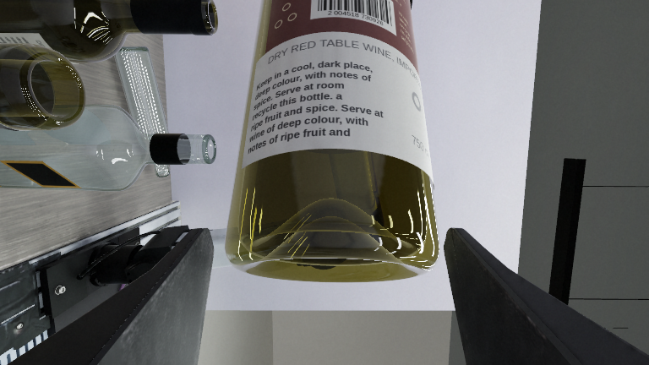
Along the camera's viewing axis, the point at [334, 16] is 10.2 cm out.
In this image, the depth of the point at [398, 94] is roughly 9.7 cm.
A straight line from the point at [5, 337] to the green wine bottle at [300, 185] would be 50.3 cm long.
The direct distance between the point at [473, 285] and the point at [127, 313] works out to 9.7 cm.
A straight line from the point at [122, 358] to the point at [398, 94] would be 10.0 cm long.
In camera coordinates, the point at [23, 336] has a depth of 38.2 cm.
